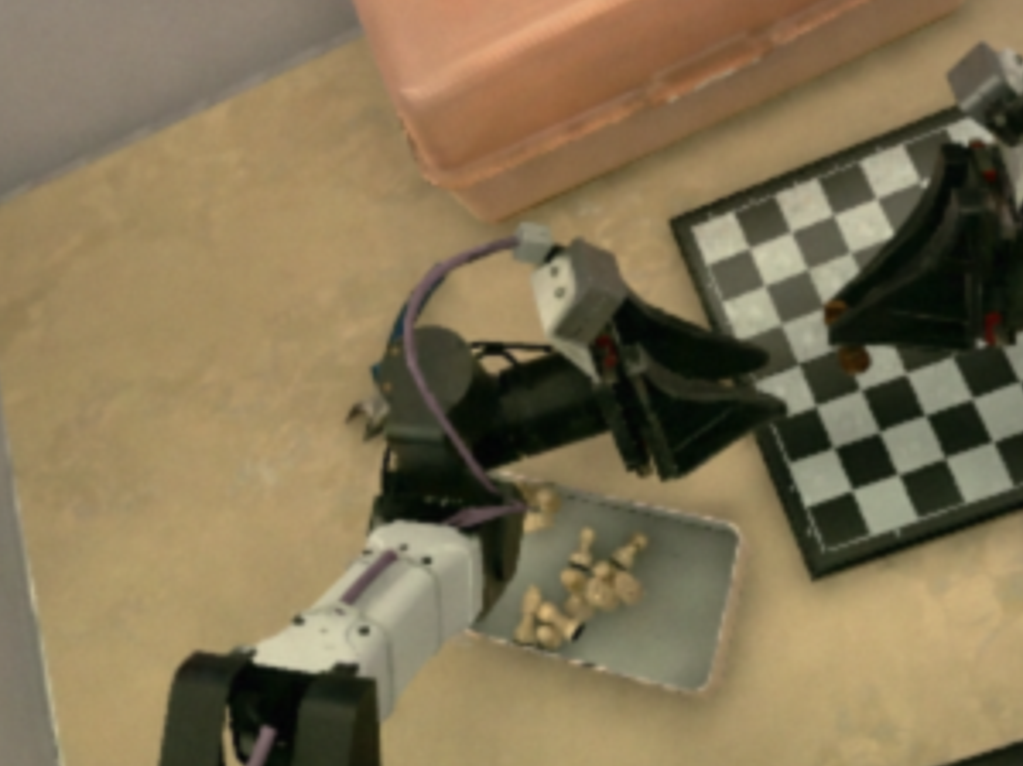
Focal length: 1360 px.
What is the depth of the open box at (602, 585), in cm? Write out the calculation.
True size ≈ 12.0 cm
Opposite edges: (585, 666), (622, 499)
Size in the image = √((622 − 585)² + (666 − 499)²) = 171 px
Depth = focal length × true size ÷ size in the image = 1360 × 12.0 ÷ 171 = 95.4 cm
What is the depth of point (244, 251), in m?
1.158
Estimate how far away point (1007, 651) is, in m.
0.874
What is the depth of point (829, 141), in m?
1.018
